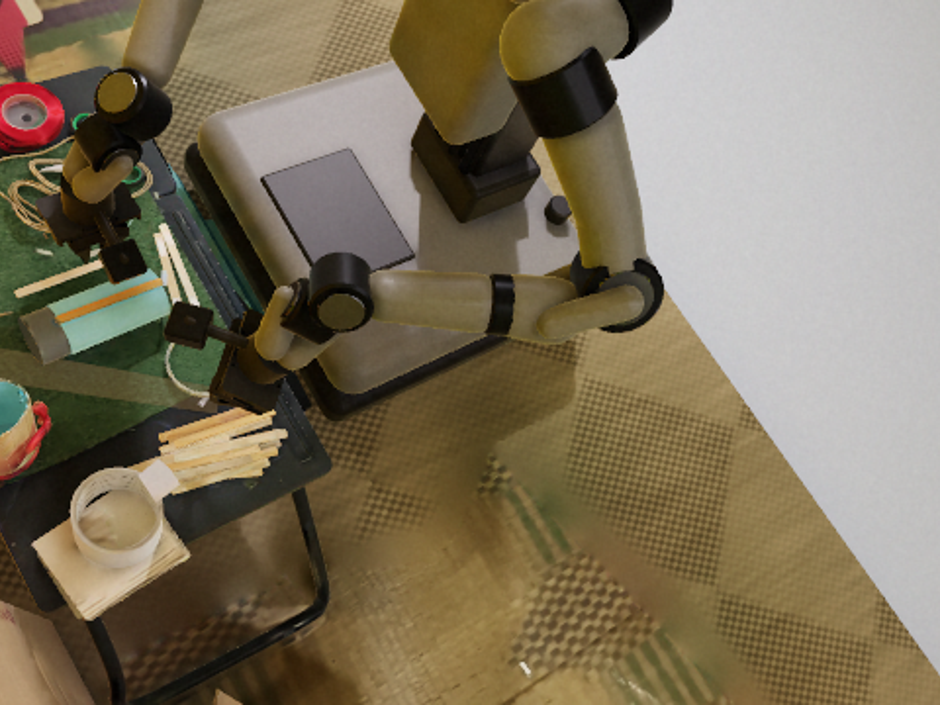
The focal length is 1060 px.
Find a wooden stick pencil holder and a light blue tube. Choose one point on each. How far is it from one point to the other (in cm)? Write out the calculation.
Wooden stick pencil holder: pixel (4, 408), depth ≈ 120.3 cm
Light blue tube: pixel (120, 302), depth ≈ 128.4 cm
Difference across the image ≈ 15.9 cm
Depth difference = 128.4 - 120.3 = 8.1 cm
Distance = √(difference across the image² + depth difference²) = √(15.9² + 8.1²) = 17.8 cm
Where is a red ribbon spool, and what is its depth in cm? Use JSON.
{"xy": [14, 120], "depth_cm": 140.5}
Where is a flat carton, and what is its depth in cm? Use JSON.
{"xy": [8, 651], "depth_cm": 108.1}
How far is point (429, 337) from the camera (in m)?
1.518
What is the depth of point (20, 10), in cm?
171.9
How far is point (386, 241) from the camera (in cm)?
154.3
